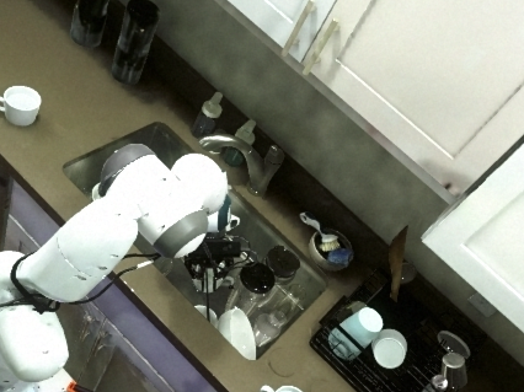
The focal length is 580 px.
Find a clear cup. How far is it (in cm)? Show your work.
Pixel: (456, 366)
Edges: (453, 352), (453, 388)
Apparent size = 388 - 352 = 36 px
True size ~ 8.1 cm
Depth = focal length * true size / apparent size = 580 * 8.1 / 36 = 130.5 cm
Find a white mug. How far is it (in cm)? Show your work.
Pixel: (14, 97)
Edges: (6, 90), (34, 119)
Apparent size = sqrt((34 - 6)**2 + (119 - 90)**2) = 40 px
True size ~ 10.1 cm
Depth = focal length * true size / apparent size = 580 * 10.1 / 40 = 146.4 cm
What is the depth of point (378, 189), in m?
1.622
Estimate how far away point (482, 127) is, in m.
1.024
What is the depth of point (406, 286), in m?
1.683
